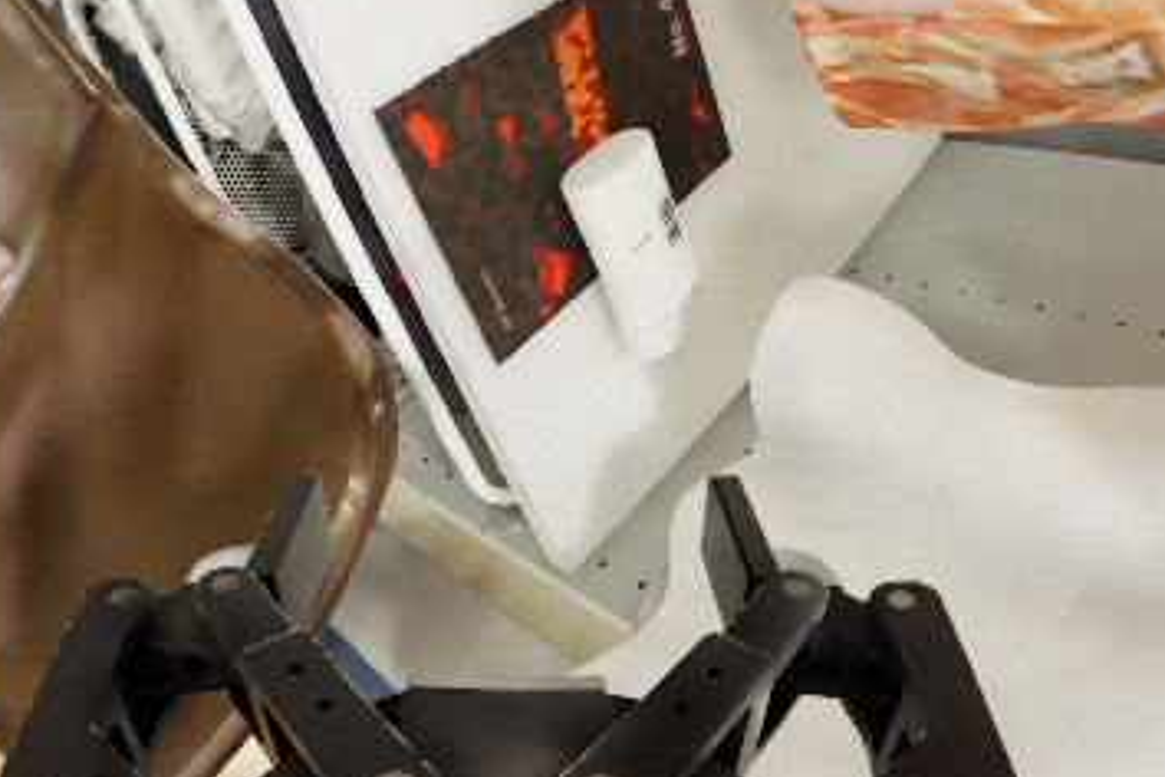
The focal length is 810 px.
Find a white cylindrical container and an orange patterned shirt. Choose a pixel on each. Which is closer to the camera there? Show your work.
White cylindrical container: at (656, 291), depth ~ 41.0 cm
Orange patterned shirt: at (1015, 11), depth ~ 23.9 cm
Comparison: 23.9 < 41.0
Answer: orange patterned shirt
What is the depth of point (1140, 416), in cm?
23.6
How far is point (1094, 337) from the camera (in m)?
0.456
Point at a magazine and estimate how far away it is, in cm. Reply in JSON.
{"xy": [640, 47], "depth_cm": 41.8}
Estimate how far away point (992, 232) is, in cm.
59.1
